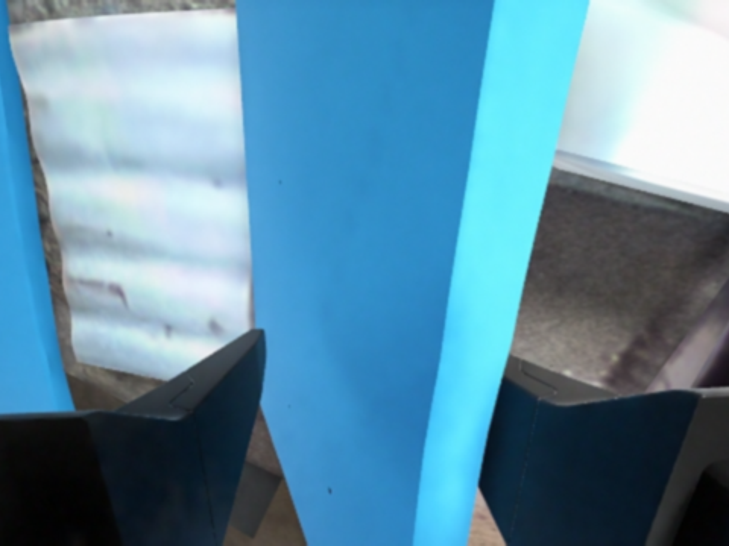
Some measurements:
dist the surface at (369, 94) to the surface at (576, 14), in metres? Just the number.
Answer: 0.034
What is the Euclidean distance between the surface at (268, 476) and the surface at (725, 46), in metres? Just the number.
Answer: 0.381
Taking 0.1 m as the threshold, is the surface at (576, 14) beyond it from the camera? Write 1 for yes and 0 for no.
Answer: 0
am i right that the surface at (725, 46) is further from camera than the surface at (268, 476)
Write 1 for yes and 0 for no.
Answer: 0
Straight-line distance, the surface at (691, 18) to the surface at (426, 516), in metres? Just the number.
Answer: 0.178
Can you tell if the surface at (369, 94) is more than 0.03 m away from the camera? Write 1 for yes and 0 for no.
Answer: 1
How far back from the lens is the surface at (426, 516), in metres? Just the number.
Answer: 0.074
